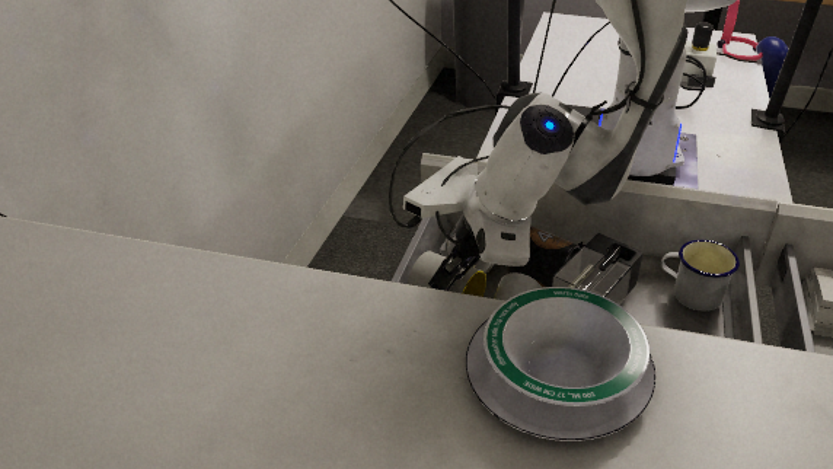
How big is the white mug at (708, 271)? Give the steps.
Physical span ≈ 11.0 cm
Edge pixels: (674, 289), (738, 257)
Apparent span = √((738 - 674)² + (289 - 257)²) = 72 px
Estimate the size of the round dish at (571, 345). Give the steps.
Physical span ≈ 16.5 cm
Edge pixels: (485, 346), (649, 346)
Apparent span = 649 - 485 = 164 px
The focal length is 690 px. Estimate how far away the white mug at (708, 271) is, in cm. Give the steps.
Depth = focal length × physical span / apparent span = 690 × 11.0 / 72 = 105.4 cm
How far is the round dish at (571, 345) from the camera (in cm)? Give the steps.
Depth = focal length × physical span / apparent span = 690 × 16.5 / 164 = 69.4 cm
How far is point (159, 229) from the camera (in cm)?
148.8
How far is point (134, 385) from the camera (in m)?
0.702
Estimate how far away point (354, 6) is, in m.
2.334
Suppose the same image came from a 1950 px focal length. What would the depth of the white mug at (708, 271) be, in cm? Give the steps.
Depth = focal length × physical span / apparent span = 1950 × 11.0 / 72 = 297.9 cm
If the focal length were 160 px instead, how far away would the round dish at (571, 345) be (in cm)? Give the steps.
Depth = focal length × physical span / apparent span = 160 × 16.5 / 164 = 16.1 cm
